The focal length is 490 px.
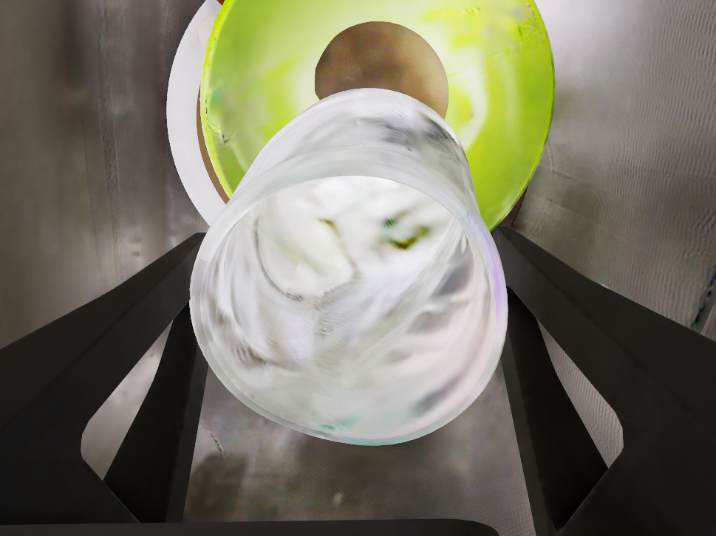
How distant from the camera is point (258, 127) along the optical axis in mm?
255

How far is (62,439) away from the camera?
0.06 metres

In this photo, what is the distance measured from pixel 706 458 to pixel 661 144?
217mm

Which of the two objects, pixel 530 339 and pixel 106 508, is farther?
pixel 530 339

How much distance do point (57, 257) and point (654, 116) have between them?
0.31m

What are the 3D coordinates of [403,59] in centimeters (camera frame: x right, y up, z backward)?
(2.5, 11.2, -26.3)

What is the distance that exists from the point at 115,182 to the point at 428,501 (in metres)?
0.27

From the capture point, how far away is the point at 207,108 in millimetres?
212

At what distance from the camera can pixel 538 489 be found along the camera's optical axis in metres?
0.10

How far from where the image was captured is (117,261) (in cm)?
29.9

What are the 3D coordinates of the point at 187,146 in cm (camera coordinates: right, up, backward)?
(-9.7, 6.9, -27.6)

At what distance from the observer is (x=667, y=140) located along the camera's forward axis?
22.2cm

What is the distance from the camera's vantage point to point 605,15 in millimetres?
255

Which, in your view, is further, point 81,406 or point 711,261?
point 711,261

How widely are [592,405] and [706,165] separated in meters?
0.13

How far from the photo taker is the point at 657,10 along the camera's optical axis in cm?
23.3

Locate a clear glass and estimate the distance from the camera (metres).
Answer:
(398, 271), 0.212 metres

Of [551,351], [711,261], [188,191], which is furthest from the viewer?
[551,351]
